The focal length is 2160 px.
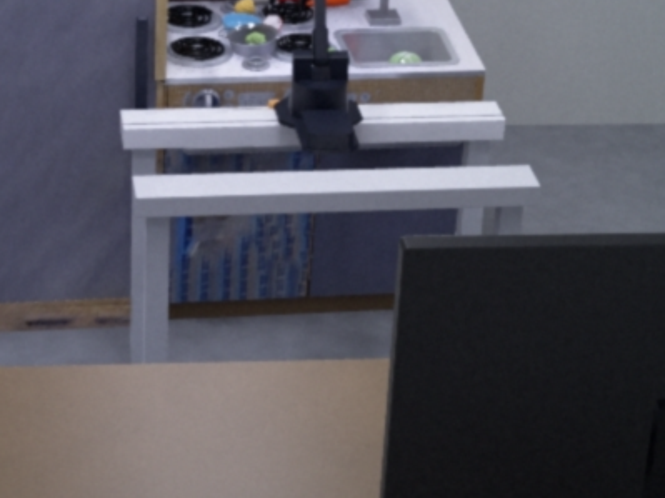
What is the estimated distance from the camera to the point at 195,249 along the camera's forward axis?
423.2cm

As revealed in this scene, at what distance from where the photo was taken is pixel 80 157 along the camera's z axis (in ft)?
13.415

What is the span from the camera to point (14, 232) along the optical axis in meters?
4.141

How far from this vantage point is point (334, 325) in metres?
4.335

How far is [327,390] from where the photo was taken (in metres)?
2.769

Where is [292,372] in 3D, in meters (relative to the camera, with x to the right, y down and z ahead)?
(-0.052, 0.160, 2.803)

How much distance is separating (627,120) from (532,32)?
347 millimetres

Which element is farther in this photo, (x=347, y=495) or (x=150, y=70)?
(x=150, y=70)

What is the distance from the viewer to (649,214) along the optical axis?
4.832 metres

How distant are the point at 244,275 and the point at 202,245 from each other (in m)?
0.111

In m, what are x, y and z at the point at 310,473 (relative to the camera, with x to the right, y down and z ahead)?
(-0.026, 0.271, 2.604)

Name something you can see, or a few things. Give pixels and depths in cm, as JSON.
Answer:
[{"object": "silver pot", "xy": [237, 35], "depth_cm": 418.9}]

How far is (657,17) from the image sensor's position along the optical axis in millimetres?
5113

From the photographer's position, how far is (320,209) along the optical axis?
3.696 m

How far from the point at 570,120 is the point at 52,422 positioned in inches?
108.60

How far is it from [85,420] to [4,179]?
58.27 inches

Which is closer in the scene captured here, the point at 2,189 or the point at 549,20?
the point at 2,189

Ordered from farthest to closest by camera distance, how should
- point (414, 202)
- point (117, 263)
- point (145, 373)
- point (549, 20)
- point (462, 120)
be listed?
point (549, 20), point (117, 263), point (462, 120), point (414, 202), point (145, 373)
